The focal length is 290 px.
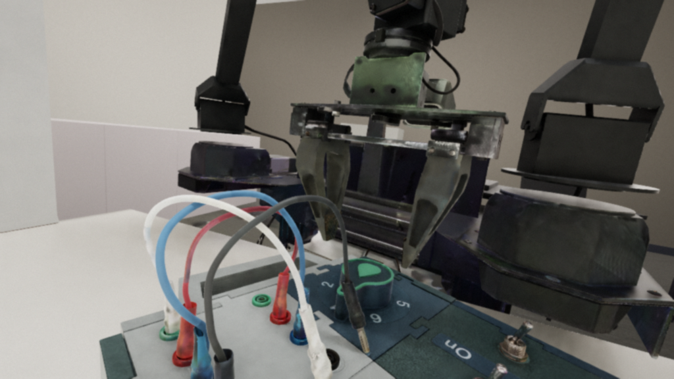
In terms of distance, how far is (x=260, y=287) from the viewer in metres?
0.223

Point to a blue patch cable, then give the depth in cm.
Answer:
[164, 288], 10.7 cm

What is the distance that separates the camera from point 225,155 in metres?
0.564

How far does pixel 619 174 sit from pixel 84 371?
0.491 metres

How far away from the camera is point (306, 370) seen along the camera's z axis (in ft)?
0.489

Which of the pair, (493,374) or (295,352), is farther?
(295,352)

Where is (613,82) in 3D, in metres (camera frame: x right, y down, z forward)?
(0.244, -0.094, 0.253)

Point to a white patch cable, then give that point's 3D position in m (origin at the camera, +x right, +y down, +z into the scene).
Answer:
(165,203), at (-0.073, 0.006, 0.122)

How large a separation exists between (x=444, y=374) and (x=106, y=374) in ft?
0.553

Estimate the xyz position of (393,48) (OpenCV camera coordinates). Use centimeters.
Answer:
(3.6, -8.9, 18.1)

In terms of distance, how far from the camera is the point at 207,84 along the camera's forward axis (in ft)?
1.812

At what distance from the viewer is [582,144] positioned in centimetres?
26.9

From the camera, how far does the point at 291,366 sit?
0.494 feet

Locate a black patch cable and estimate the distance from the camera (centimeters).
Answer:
[207,303], 10.7 centimeters

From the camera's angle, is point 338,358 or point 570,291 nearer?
point 338,358

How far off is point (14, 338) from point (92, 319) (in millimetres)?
52

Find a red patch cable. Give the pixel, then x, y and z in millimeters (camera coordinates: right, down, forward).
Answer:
(186,301), at (-74, 56, 142)

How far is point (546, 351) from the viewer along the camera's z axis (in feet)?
0.616

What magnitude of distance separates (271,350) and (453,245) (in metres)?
0.394

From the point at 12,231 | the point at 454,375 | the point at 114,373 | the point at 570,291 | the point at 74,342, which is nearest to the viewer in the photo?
the point at 114,373

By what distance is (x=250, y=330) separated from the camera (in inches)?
6.86
